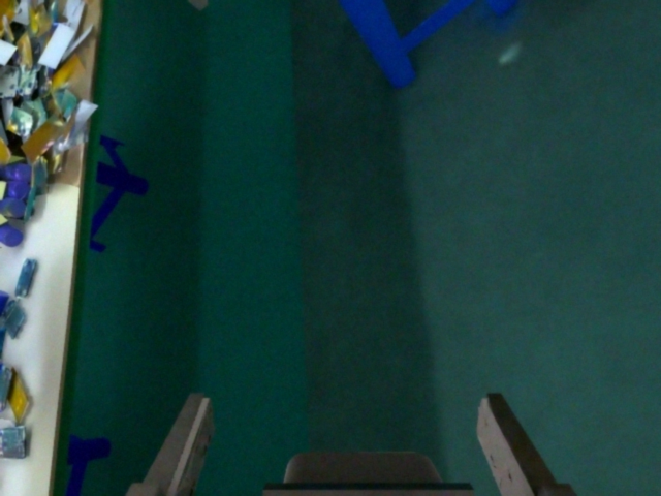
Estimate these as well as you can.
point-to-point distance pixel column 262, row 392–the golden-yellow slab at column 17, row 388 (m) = 0.9
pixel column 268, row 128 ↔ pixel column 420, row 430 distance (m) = 1.0
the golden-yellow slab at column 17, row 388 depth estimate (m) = 0.4
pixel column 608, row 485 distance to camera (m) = 0.8
